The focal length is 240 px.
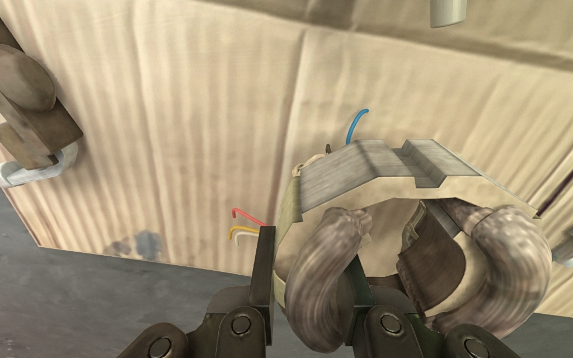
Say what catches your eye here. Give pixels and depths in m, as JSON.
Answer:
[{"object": "wound stator", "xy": [446, 248], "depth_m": 0.100}]

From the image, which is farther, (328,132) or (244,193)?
(244,193)

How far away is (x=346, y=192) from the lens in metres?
0.073

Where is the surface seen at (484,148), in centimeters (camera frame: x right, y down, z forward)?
(11.0, -1.7, 13.4)

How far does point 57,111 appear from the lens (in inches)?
4.99

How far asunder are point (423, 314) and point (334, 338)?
0.044 m

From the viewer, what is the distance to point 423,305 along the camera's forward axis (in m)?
0.102

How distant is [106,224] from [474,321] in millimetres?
220

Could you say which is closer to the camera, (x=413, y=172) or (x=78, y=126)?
(x=413, y=172)

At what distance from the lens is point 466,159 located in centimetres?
13.8

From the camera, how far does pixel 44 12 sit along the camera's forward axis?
0.109m

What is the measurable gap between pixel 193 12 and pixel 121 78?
0.168 feet

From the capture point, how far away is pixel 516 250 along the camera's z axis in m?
0.070

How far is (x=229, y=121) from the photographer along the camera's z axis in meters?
0.132

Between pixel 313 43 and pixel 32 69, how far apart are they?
0.131 meters

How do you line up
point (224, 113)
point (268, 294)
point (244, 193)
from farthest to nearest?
point (244, 193) > point (224, 113) > point (268, 294)

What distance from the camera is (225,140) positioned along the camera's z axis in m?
0.138

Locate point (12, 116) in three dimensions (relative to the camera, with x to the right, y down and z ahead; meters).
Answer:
(-0.124, -0.028, 0.109)
